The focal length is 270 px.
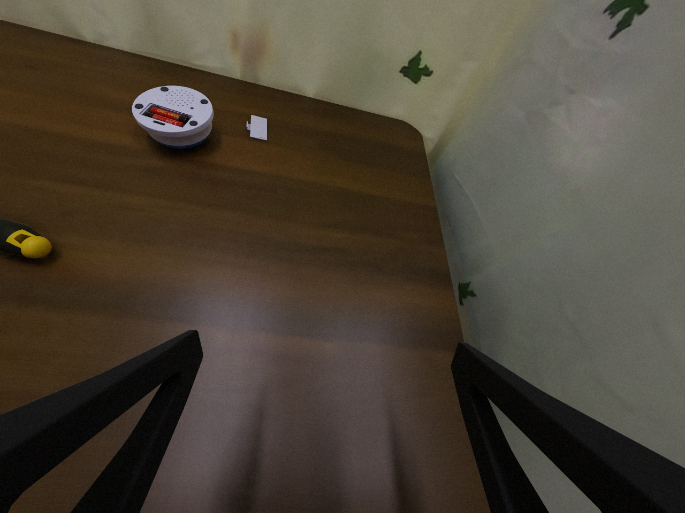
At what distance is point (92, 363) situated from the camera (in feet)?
0.73

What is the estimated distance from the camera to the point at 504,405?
7.7cm

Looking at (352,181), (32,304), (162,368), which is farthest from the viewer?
(352,181)

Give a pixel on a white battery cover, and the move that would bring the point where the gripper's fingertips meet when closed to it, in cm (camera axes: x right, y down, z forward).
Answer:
[259, 123], offset (-12.2, -24.2, 31.3)

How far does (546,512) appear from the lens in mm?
76

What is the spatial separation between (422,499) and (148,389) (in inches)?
9.77

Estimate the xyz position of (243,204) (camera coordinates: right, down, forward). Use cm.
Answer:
(-12.2, -6.5, 33.7)

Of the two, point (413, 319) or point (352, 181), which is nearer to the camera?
point (413, 319)

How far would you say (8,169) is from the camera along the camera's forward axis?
292 mm

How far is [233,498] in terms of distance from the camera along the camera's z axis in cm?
19.8

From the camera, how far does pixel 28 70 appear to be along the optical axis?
1.224ft

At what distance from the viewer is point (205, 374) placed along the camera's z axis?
23.5 centimetres

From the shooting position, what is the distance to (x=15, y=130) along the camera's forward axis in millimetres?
319

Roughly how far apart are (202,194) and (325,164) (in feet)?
0.57

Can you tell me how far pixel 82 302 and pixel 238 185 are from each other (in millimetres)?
197

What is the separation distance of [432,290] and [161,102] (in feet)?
1.34

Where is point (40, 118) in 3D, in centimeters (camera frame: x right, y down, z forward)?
(-37.2, -17.0, 33.6)
